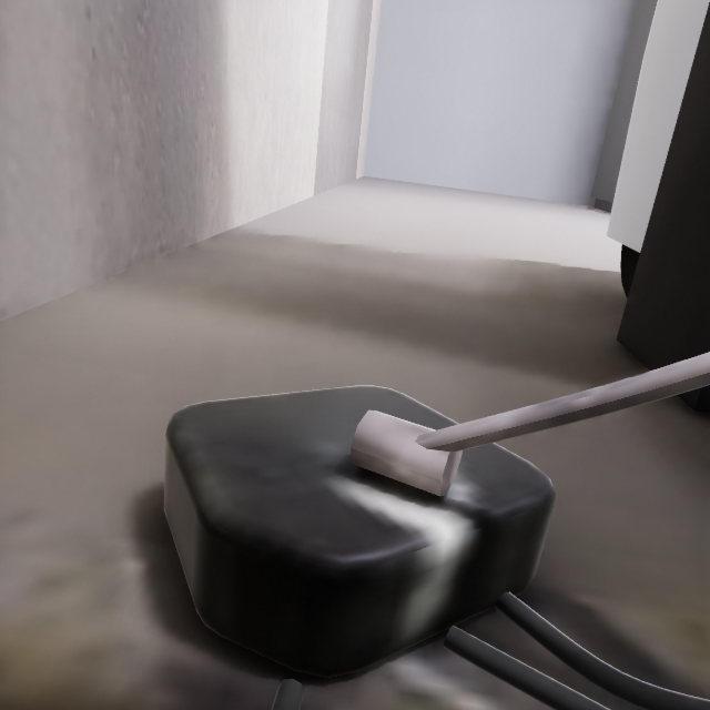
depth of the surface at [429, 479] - 6.3 inches.
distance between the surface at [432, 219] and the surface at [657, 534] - 41.7 inches.
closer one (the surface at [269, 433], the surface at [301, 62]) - The surface at [269, 433].
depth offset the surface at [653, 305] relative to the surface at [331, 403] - 8.2 inches.
